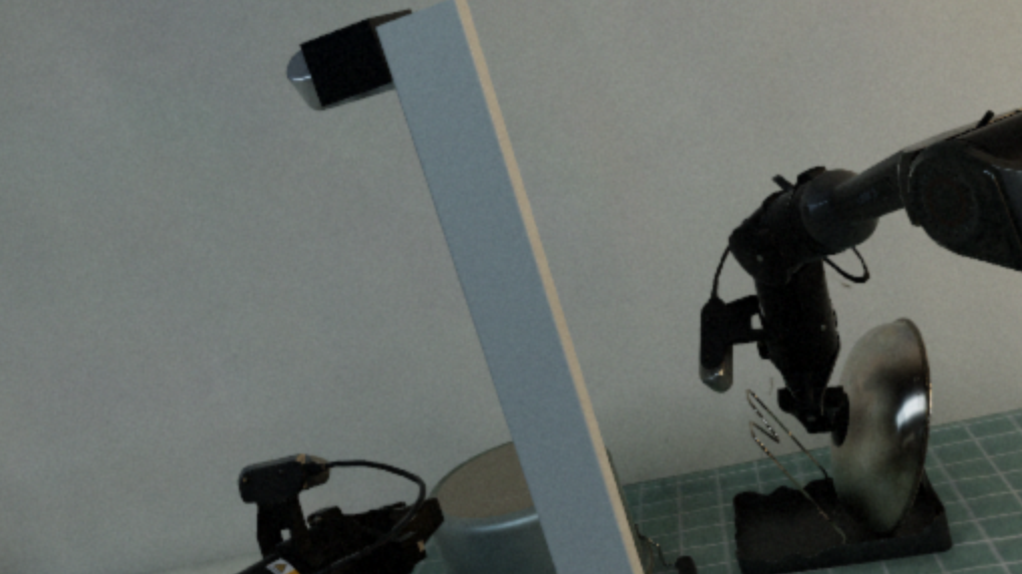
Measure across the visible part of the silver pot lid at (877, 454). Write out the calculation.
Actual size ≈ 20.2 cm
Opposite edges: (867, 529), (896, 319)
Size in the image = √((896 − 867)² + (529 − 319)²) = 212 px
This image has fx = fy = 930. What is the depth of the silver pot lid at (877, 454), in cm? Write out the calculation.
Distance = focal length × actual size / size in the image = 930 × 20.2 / 212 = 88.6 cm
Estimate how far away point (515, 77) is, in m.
1.095
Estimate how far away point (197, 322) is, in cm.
129.6
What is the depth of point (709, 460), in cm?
118.6
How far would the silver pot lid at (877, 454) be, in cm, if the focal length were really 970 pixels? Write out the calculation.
Distance = focal length × actual size / size in the image = 970 × 20.2 / 212 = 92.4 cm
